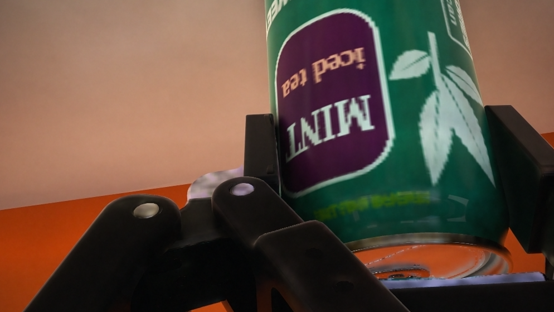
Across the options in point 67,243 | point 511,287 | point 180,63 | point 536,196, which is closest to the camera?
point 511,287

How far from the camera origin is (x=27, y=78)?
253 mm

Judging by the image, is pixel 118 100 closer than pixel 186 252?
No

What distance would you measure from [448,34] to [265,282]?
88mm

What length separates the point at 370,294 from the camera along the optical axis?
0.085 meters

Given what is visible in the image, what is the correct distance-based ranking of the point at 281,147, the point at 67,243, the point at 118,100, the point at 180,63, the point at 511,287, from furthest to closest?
the point at 67,243 > the point at 118,100 > the point at 180,63 > the point at 281,147 > the point at 511,287

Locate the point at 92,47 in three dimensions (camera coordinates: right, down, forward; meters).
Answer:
(-0.069, -0.041, 0.237)

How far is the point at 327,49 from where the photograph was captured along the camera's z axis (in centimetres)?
15.3

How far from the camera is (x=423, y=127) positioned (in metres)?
0.138

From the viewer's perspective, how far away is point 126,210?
0.114 meters

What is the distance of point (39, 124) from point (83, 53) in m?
0.060

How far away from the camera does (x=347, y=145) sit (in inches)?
5.46

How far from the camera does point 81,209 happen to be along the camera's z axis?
349 millimetres

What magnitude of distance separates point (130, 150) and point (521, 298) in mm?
240

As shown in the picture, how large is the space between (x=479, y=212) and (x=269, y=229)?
0.171 ft

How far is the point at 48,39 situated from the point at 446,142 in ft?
0.521

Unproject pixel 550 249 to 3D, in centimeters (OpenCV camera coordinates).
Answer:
(5.7, 2.0, 13.1)

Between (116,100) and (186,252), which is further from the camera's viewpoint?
(116,100)

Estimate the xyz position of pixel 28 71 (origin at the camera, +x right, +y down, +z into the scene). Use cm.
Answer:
(-9.8, -3.3, 24.9)

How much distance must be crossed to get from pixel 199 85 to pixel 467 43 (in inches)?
4.90

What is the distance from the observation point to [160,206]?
0.381 ft

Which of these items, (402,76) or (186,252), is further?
(402,76)

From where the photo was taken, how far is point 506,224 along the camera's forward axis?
144 millimetres
